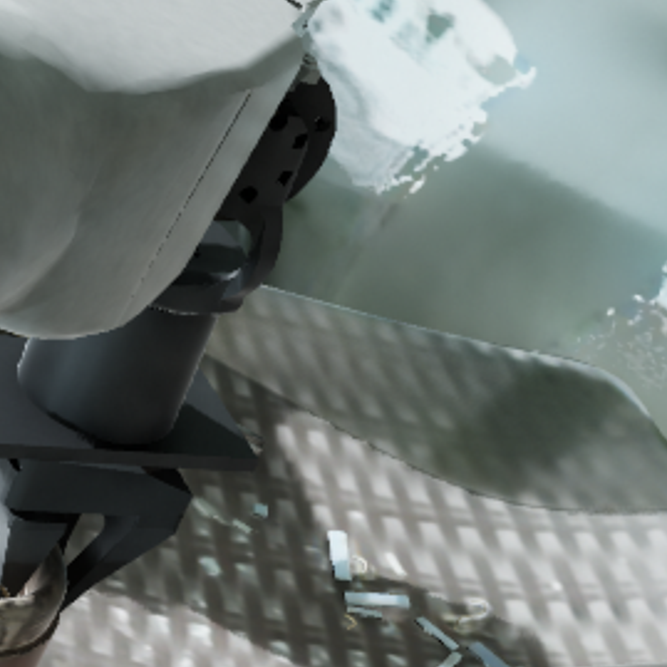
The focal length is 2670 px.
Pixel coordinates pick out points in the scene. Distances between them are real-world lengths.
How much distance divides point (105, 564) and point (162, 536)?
2.4 centimetres

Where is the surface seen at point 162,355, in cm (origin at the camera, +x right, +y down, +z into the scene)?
(-5.7, 0.7, 88.2)

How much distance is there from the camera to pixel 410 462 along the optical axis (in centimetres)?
116.1

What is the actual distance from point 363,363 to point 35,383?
0.317 m

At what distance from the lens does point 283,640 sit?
105.9 centimetres

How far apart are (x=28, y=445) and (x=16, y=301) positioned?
0.545ft

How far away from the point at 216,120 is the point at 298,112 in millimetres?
113

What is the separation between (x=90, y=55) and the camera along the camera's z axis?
705mm

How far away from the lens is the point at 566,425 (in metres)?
1.195

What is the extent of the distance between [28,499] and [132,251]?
168mm

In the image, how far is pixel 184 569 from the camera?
107.5 cm

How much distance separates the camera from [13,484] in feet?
2.903

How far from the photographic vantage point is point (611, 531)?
3.773 ft

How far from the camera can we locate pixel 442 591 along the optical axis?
3.636 ft

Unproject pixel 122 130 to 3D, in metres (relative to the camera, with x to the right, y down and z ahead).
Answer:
(-0.055, -0.053, 0.704)

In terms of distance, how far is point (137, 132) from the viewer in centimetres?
70.8

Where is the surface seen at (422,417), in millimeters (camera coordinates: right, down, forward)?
(40, 37, 1181)
